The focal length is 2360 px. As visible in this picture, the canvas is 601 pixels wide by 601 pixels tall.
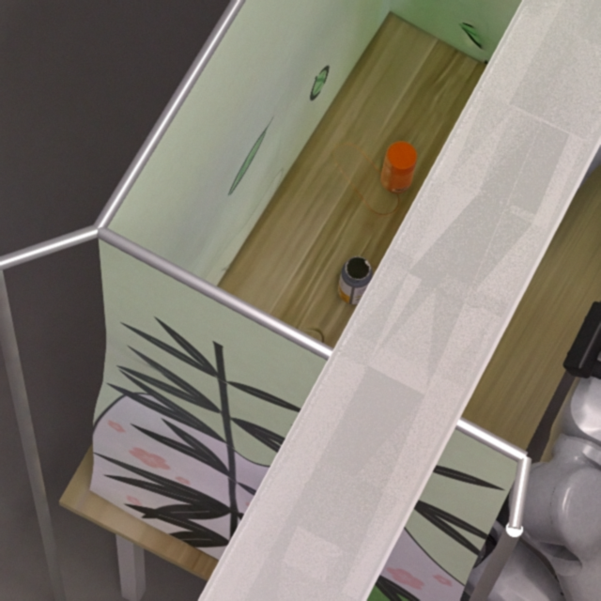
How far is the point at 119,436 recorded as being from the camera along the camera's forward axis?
136.57 inches

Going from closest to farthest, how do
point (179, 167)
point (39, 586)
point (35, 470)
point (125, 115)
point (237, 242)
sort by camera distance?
1. point (179, 167)
2. point (35, 470)
3. point (237, 242)
4. point (39, 586)
5. point (125, 115)

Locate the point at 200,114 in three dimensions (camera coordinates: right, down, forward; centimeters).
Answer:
(-12.8, -23.9, 302.3)

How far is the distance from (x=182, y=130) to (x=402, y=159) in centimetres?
98.3

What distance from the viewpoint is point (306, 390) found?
9.554 feet

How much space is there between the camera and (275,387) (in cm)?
296.5

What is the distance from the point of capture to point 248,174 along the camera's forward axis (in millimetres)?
3590

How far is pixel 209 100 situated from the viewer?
119.43 inches

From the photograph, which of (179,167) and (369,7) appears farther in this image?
(369,7)

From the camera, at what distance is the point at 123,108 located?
15.881ft

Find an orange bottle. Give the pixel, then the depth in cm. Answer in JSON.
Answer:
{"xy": [395, 179], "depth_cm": 393.9}

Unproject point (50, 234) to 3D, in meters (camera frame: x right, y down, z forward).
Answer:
(-0.503, -0.133, 4.736)

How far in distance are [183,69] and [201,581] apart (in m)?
1.08

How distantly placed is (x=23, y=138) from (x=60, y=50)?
21.3 centimetres

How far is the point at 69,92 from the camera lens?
4.85m

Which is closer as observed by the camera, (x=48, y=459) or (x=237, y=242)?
(x=237, y=242)

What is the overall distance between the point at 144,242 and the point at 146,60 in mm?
1846

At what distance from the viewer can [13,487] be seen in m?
4.55
